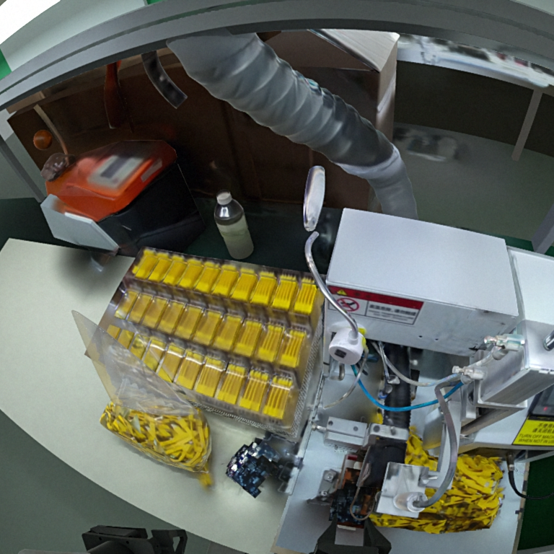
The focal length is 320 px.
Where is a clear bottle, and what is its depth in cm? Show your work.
Pixel: (233, 229)
Edges: (220, 232), (247, 225)
Span in pixels = sqrt((247 - 220)^2 + (232 - 225)^2) = 28 px
Actual span ≈ 6.2 cm
Depth = focal length * actual span / span in pixels = 320 * 6.2 / 28 = 70.9 cm
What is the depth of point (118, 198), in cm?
58.1
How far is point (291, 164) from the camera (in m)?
0.763
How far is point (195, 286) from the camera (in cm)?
55.4
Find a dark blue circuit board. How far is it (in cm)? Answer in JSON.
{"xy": [257, 470], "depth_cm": 41.6}
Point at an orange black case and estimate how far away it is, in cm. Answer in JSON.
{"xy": [147, 179], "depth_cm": 63.0}
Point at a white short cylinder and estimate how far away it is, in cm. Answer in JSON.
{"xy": [346, 349], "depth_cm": 32.7}
